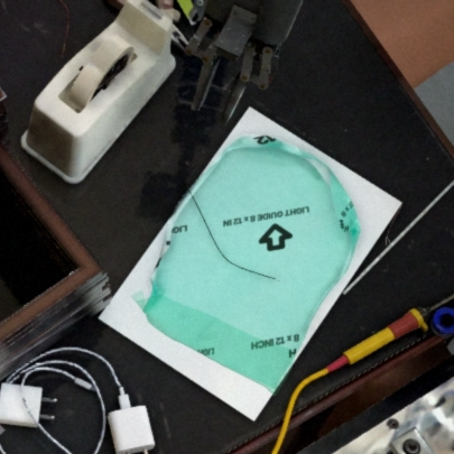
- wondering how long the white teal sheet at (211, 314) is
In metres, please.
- 0.30 m
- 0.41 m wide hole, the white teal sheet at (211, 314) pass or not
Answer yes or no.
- Yes
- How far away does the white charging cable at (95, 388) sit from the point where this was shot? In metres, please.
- 2.09 m
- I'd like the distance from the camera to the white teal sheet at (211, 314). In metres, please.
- 2.12 m
